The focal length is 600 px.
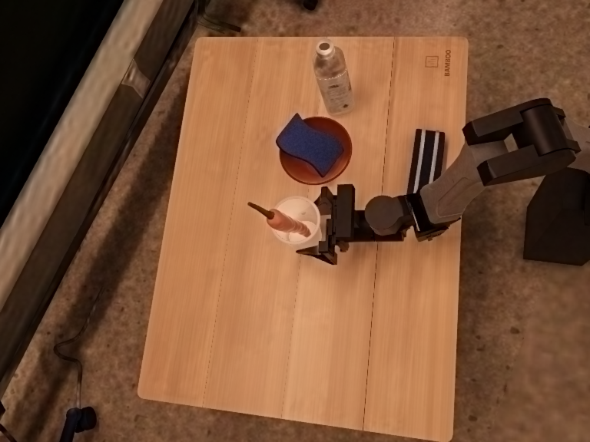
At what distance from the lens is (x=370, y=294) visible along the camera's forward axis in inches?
44.66

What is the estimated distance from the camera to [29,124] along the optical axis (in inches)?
57.00

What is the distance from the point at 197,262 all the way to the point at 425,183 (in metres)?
0.480

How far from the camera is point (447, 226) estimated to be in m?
1.036

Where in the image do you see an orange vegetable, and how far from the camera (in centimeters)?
(290, 222), 105.3 centimeters

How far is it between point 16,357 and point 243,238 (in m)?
0.919

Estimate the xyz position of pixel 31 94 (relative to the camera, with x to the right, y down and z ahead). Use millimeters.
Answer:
(-623, -301, 1421)

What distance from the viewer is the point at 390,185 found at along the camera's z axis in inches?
46.64

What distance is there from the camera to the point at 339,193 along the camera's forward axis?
0.989 metres

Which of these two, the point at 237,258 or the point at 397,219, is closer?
the point at 397,219

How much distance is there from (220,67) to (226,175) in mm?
259

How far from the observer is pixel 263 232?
1210 mm

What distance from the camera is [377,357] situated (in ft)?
3.612

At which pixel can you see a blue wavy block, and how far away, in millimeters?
(313, 151), 1169 millimeters

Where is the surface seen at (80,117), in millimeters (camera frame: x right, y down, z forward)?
(-506, -245, 1415)

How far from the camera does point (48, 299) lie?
175.4 centimetres

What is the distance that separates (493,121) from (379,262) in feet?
1.345

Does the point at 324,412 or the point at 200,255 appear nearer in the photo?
the point at 324,412

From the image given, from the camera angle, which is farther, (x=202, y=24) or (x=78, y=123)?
(x=202, y=24)
